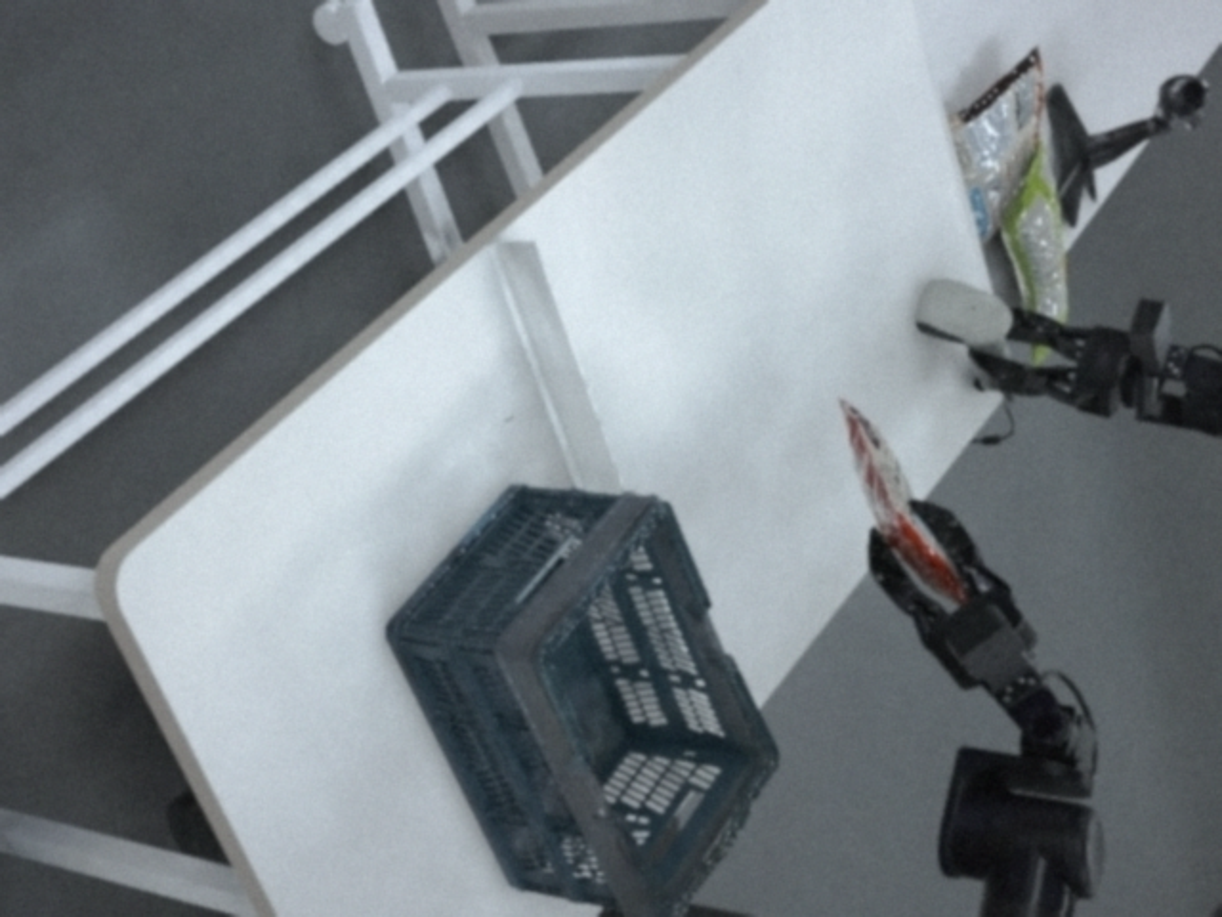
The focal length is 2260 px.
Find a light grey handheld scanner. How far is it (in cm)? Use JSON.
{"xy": [948, 314], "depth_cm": 242.4}
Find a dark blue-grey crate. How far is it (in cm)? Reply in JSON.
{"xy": [552, 746], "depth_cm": 177.1}
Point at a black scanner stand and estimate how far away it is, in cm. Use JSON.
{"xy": [1179, 90], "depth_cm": 271.5}
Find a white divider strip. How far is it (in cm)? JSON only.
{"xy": [596, 453], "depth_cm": 196.6}
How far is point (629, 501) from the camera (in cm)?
183.1
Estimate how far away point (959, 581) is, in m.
1.958
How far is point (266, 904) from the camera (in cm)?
173.2
